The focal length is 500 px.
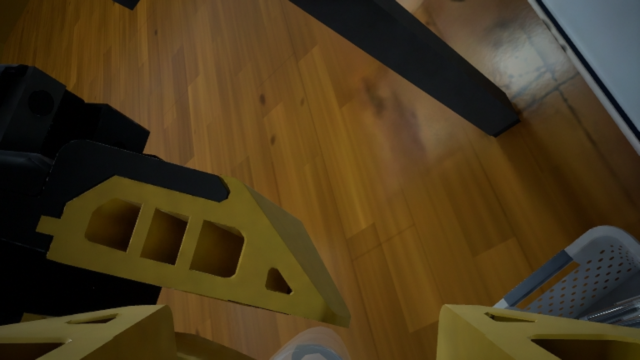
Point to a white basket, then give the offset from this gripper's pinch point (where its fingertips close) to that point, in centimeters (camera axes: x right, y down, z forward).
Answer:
[622,286], offset (31.0, 8.5, 43.0)

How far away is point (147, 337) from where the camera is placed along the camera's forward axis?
6.3 centimetres

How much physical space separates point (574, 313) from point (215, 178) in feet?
1.720

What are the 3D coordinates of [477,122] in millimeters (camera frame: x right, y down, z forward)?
(194, -70, 608)

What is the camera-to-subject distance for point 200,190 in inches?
4.20

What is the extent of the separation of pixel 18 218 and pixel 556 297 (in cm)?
48.5

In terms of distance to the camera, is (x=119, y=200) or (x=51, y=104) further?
(x=51, y=104)

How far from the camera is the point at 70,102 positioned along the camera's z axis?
0.140 meters

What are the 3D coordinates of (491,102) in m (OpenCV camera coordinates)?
(0.199, -0.091, 0.578)

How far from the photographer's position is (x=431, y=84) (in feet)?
1.724

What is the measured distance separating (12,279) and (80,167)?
0.035 m

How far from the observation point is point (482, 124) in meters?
0.614

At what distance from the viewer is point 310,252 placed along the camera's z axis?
11.9cm

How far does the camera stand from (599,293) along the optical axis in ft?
1.662

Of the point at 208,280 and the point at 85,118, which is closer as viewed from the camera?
the point at 208,280

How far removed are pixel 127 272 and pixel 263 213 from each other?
30 millimetres

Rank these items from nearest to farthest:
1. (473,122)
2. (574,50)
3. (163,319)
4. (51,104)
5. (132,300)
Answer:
1. (163,319)
2. (51,104)
3. (132,300)
4. (574,50)
5. (473,122)

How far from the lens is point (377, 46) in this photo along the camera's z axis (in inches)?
18.13
